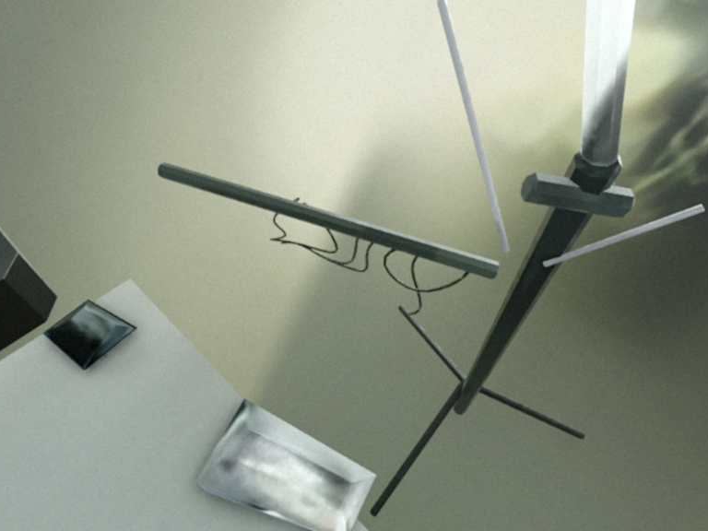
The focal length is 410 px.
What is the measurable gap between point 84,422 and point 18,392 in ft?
0.227

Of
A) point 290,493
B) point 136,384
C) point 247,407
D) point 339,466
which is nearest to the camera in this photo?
point 290,493

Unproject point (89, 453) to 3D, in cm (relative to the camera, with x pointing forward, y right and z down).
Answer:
(30.6, -20.7, 14.6)

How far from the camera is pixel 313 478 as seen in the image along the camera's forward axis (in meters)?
0.281

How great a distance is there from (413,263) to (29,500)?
0.353 meters

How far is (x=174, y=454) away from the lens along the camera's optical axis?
311 millimetres

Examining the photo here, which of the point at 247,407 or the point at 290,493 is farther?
the point at 247,407

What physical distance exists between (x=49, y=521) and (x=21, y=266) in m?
1.034

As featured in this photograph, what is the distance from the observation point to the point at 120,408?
329 mm

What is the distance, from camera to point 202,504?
0.957ft

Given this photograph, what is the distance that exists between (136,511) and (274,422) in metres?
0.113

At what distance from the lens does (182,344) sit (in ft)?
1.210

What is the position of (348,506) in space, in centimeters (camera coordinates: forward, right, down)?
(27.5, -0.5, 16.1)

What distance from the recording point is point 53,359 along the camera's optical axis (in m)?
0.350

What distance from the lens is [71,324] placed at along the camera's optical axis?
13.72 inches

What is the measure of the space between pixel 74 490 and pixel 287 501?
0.162 meters

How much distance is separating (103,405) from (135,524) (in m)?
0.099

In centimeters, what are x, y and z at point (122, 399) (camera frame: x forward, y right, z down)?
(33.3, -19.7, 11.3)

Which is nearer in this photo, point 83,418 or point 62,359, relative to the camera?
point 83,418

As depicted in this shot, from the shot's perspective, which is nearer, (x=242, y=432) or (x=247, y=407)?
(x=242, y=432)

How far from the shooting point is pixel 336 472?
11.27 inches

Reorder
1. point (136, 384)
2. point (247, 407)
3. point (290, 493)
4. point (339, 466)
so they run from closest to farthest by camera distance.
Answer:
point (290, 493) < point (339, 466) < point (247, 407) < point (136, 384)

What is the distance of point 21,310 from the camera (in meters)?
1.057
